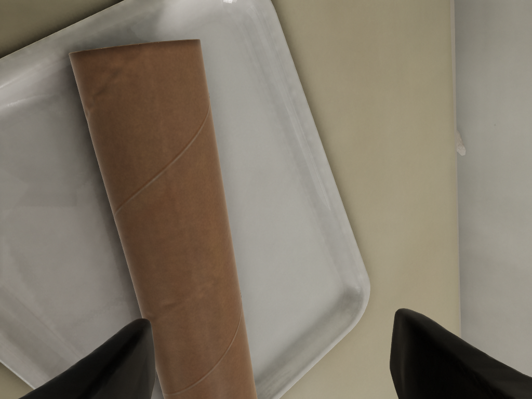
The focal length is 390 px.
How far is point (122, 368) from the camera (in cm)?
9.1
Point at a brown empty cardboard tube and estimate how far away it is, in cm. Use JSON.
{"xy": [181, 163], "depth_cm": 14.9}
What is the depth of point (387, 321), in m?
0.350
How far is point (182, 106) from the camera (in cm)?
14.4
